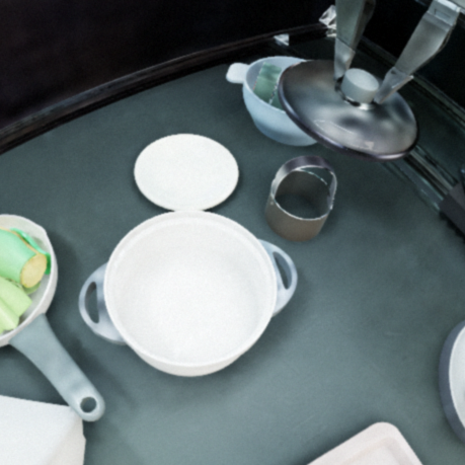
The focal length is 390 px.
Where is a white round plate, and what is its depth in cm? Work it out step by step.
Pixel: (169, 163)
Edge pixels: (134, 172), (237, 172)
Size in pixels = 237 − 134 = 103 px
Actual size ≈ 9.8 cm
Distance from the camera = focal length × actual size ÷ size in pixels = 390 × 9.8 ÷ 103 = 37.1 cm
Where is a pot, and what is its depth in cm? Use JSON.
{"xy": [169, 301], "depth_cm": 30.3}
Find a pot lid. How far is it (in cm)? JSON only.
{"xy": [385, 131], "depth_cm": 23.3}
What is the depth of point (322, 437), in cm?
25.4
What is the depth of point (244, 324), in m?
0.294
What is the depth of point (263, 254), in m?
0.266
